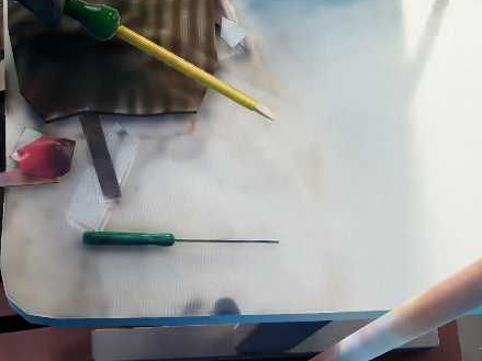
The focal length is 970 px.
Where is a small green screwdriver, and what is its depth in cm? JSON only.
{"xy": [103, 238], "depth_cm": 59.4}
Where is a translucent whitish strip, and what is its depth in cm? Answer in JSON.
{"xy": [89, 200], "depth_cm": 60.9}
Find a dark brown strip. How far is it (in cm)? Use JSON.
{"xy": [90, 133], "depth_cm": 62.4}
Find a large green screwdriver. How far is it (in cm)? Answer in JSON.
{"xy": [94, 18], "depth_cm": 61.0}
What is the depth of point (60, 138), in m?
0.615
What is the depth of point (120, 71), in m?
0.625
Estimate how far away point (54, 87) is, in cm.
62.1
